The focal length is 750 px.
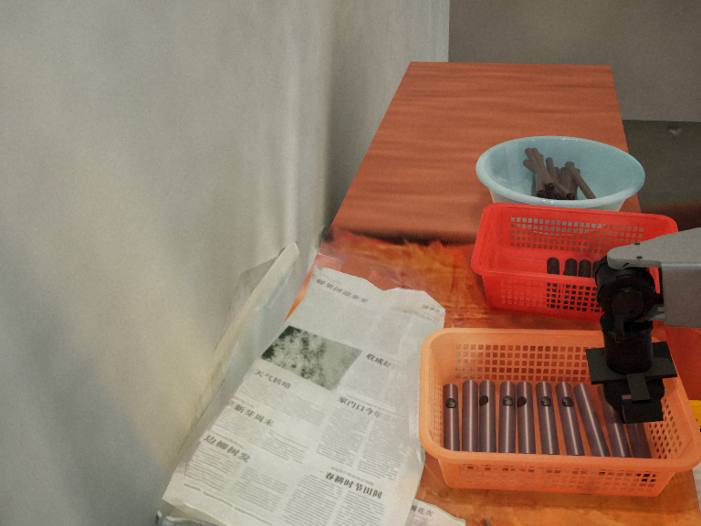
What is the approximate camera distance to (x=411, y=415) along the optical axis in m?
1.005

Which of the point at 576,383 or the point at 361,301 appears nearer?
the point at 576,383

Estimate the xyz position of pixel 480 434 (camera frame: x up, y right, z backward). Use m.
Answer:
(-0.228, 0.174, -1.006)

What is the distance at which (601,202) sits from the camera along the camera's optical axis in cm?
139.5

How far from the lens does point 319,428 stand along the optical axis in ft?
3.128

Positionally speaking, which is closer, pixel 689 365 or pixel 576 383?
pixel 576 383

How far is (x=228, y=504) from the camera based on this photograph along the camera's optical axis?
0.834 metres

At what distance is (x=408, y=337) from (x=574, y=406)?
259 mm

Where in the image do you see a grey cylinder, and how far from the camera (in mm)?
(549,439), 986 mm

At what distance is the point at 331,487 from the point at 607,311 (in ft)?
1.269

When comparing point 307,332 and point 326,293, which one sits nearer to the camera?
point 307,332

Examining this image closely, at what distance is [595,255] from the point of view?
138.3 centimetres

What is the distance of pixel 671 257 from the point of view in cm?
85.3

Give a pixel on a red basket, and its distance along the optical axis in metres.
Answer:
(523, 268), 1.396 metres

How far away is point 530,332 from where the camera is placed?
105.6 cm

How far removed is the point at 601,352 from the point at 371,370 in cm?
31.0

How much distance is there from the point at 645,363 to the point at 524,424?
0.177 m

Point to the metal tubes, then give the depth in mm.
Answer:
[563, 184], 1547 mm

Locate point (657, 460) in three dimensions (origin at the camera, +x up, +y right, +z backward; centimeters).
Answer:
(-22.6, 35.1, -86.2)

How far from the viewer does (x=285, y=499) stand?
855 mm
